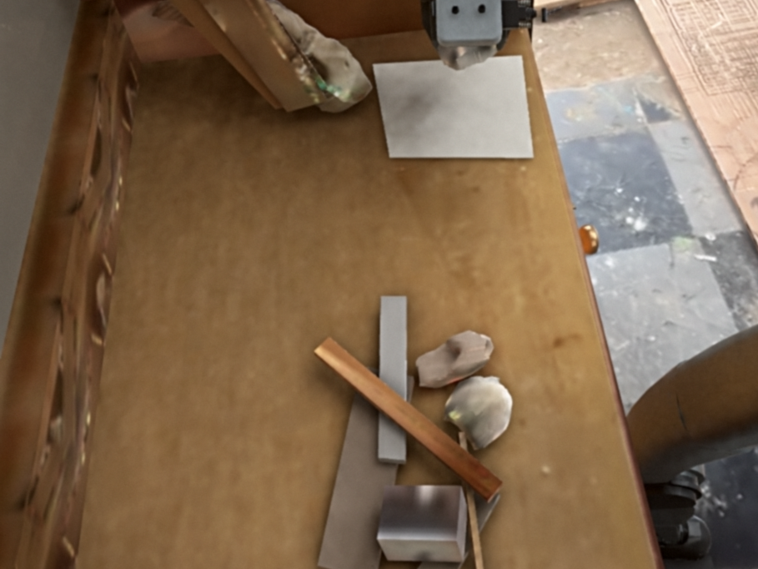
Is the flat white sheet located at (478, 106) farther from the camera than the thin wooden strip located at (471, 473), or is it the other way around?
The flat white sheet

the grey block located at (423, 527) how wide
6 centimetres

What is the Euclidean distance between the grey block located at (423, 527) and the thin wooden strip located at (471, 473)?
5 centimetres

